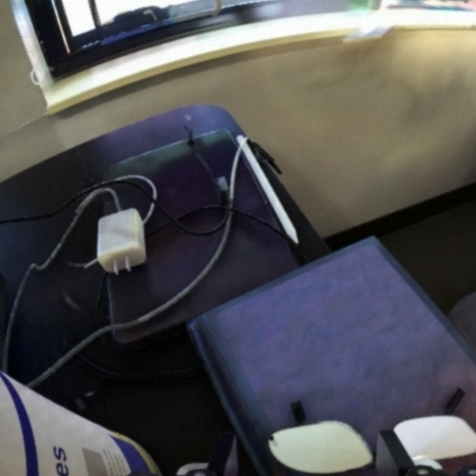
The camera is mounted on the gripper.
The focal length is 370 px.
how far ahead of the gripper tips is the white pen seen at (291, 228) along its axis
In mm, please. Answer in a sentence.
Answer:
The approach-axis offset between the TCP and the white pen seen at (291, 228) is 199mm.
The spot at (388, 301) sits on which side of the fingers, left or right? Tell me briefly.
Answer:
The spot at (388, 301) is positioned to the gripper's right.
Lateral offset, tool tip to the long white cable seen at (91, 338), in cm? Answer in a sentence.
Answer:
Seen from the wrist camera, the long white cable seen at (91, 338) is offset from the fingertips by 17.1cm left.
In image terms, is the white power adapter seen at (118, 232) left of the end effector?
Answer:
Yes.
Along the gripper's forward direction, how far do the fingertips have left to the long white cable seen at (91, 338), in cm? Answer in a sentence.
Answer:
Ignoring sideways offset, the long white cable seen at (91, 338) is ahead of the fingertips along the gripper's axis by 10.2cm.
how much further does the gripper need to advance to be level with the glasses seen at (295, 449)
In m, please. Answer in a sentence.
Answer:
The remaining forward travel before the fingers are even with the glasses seen at (295, 449) is 0.023m.
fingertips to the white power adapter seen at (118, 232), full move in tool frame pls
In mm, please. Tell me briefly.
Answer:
Go 169mm left, 116mm up and 153mm forward.
